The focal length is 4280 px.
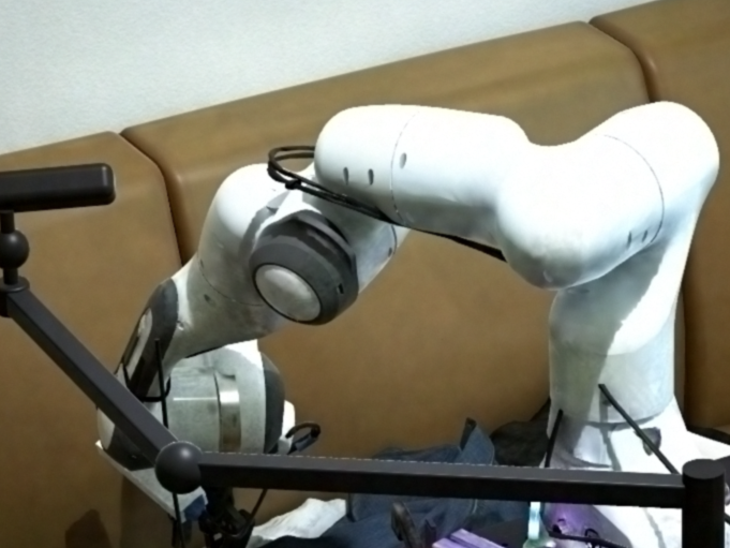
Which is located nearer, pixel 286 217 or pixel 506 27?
pixel 286 217

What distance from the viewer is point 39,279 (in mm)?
4445

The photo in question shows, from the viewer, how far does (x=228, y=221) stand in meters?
3.96

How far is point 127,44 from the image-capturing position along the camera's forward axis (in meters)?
4.61

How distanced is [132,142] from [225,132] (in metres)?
0.10

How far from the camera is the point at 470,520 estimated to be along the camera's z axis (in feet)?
14.45

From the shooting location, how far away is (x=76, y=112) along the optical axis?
15.109ft

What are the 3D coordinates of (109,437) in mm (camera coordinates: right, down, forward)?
(-251, 161, 4215)

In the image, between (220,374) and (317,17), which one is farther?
(317,17)

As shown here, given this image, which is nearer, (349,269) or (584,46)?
(349,269)

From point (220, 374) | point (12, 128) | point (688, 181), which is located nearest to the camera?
point (688, 181)

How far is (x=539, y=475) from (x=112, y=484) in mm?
1417

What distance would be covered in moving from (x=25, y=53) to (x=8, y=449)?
1.418 ft

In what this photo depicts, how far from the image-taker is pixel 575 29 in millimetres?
4830

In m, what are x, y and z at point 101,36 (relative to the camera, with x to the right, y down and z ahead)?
(-0.282, -0.254, 4.586)

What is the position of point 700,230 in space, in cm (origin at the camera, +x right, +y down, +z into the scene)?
(37.6, -4.9, 479.6)

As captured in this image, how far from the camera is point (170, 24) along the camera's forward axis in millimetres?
4623

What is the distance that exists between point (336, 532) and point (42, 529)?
1.020ft

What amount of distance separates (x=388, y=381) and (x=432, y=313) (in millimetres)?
88

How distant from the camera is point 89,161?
14.869 ft

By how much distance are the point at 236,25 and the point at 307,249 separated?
33.82 inches

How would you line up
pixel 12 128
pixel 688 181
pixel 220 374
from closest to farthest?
pixel 688 181 < pixel 220 374 < pixel 12 128

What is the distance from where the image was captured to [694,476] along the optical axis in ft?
10.21
